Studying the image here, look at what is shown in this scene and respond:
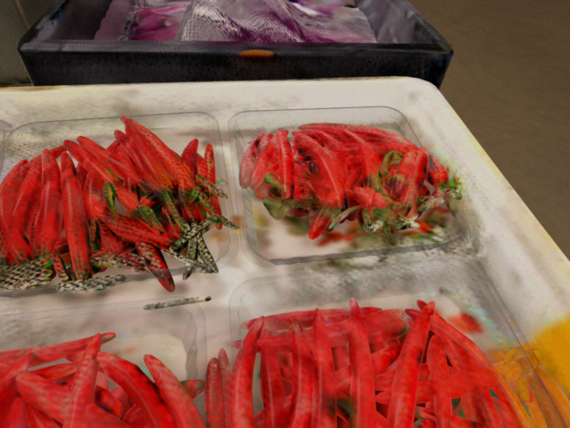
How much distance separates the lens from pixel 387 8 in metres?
0.502

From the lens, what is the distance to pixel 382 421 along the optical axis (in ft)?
0.467

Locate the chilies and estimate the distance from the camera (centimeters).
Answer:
[296,177], 22.7 centimeters

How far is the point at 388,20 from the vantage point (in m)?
0.501

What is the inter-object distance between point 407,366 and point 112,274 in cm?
15.0

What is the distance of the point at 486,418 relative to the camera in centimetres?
15.3

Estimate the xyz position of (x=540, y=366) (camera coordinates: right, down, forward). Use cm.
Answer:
(12.4, 7.4, 18.6)

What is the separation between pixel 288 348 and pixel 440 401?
0.064 m

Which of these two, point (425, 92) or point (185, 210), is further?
point (425, 92)

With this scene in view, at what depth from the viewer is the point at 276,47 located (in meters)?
0.356

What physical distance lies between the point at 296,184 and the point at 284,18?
296mm

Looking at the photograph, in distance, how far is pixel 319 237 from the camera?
226mm

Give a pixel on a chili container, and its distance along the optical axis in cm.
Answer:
(295, 293), 19.2 cm

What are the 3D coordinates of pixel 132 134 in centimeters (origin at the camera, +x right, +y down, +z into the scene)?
(-9.4, -4.9, 23.6)

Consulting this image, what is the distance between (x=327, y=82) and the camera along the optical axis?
0.282 meters

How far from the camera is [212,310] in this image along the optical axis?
0.192m

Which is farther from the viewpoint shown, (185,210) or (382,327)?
(185,210)

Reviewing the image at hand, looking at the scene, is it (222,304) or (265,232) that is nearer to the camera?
(222,304)
